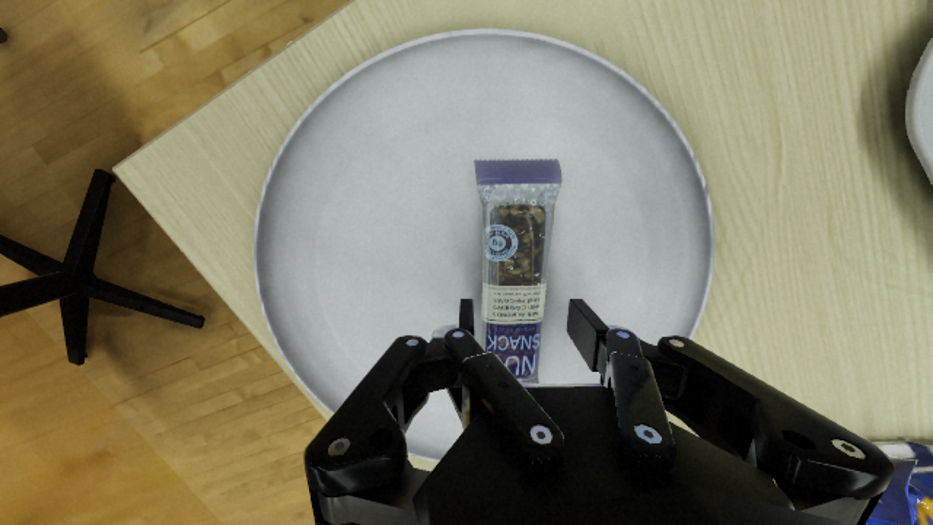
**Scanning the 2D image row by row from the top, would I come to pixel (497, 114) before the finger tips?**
yep

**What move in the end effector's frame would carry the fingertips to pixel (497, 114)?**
1.4 cm left, then 10.7 cm up, then 1.8 cm forward

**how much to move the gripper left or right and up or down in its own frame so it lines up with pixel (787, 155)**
15.1 cm right, then 8.7 cm up

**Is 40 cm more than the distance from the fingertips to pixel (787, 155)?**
yep

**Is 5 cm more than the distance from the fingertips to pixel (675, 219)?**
nope

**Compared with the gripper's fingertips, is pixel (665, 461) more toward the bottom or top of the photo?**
bottom

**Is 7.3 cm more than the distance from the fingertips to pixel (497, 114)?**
nope

